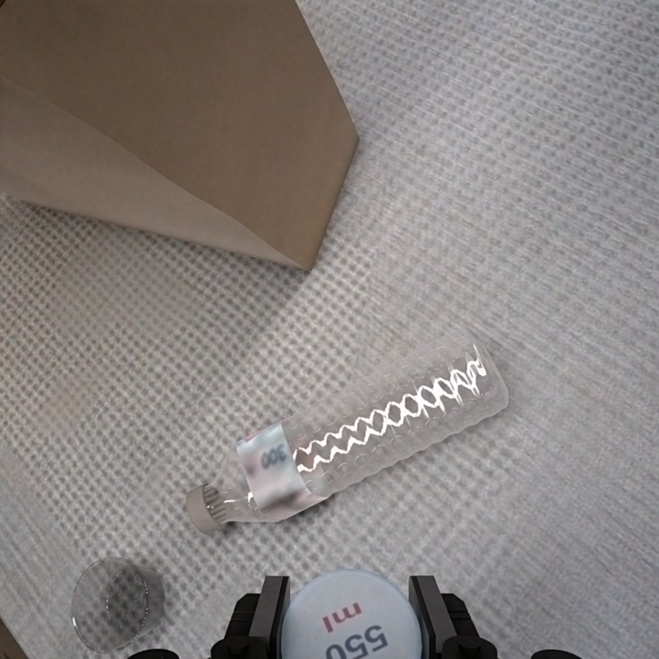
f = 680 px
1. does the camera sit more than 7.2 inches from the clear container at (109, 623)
yes
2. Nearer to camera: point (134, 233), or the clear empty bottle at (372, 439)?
the clear empty bottle at (372, 439)
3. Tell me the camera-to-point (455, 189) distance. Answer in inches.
18.4 inches
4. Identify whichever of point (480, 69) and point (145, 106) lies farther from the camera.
point (480, 69)
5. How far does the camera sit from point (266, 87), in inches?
14.9 inches
